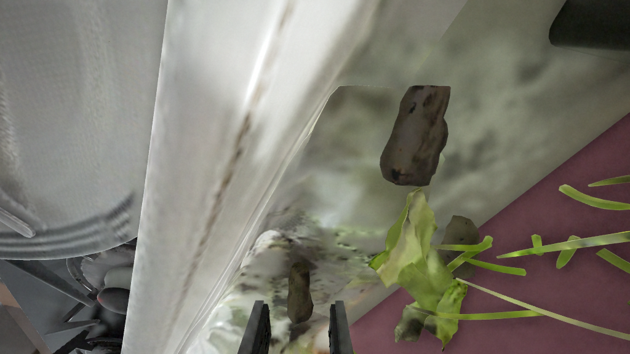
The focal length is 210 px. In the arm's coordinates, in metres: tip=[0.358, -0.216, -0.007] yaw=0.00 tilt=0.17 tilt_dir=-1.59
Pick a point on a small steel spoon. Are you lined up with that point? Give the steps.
Small steel spoon: pixel (14, 225)
Going straight down, the gripper lands at: (304, 248)
Error right in the picture ≈ -0.136 m
Error up in the picture ≈ 0.041 m
Picture right, in the arm's axes = (cos(yaw), sin(yaw)) = (cos(0.00), sin(0.00)) = (1.000, 0.000)
Picture up, in the arm's axes = (-sin(yaw), cos(yaw)) = (0.000, 1.000)
Move = error right × picture right + error up × picture up = -0.136 × (1.000, 0.000) + 0.041 × (0.000, 1.000) = (-0.136, 0.041) m
New position = tip + move = (0.358, -0.216) + (-0.136, 0.041) = (0.222, -0.175) m
Length of the move = √((-0.136)² + 0.041²) = 0.142 m
Lined up (within 0.02 m)? 0.142 ≥ 0.02, so no
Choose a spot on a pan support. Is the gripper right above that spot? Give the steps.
Pan support: pixel (40, 269)
Going straight down, the gripper lands at: (304, 248)
Error right in the picture ≈ -0.220 m
Error up in the picture ≈ -0.043 m
Picture right, in the arm's axes = (cos(yaw), sin(yaw)) = (cos(0.00), sin(0.00)) = (1.000, 0.000)
Picture up, in the arm's axes = (-sin(yaw), cos(yaw)) = (0.000, 1.000)
Move = error right × picture right + error up × picture up = -0.220 × (1.000, 0.000) + (-0.043) × (0.000, 1.000) = (-0.220, -0.043) m
New position = tip + move = (0.358, -0.216) + (-0.220, -0.043) = (0.138, -0.259) m
Length of the move = √((-0.220)² + (-0.043)²) = 0.224 m
Lined up (within 0.02 m)? 0.224 ≥ 0.02, so no
